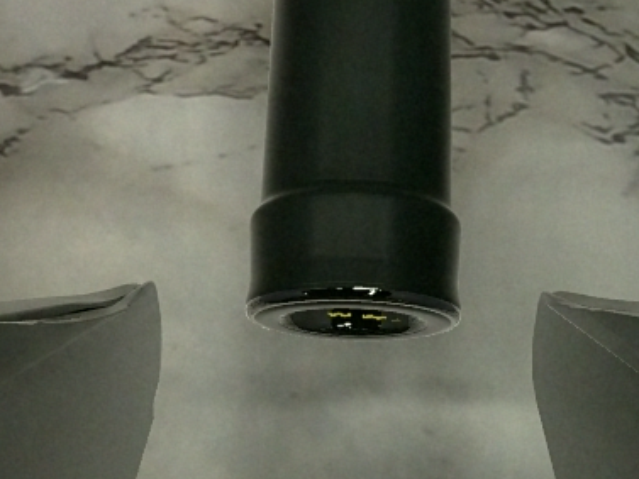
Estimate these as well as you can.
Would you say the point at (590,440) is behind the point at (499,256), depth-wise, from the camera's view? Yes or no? no
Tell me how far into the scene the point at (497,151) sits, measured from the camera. ~163 millimeters
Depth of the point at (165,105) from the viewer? ~167 millimeters
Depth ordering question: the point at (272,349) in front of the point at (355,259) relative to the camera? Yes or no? no
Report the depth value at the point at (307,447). ~145 millimeters
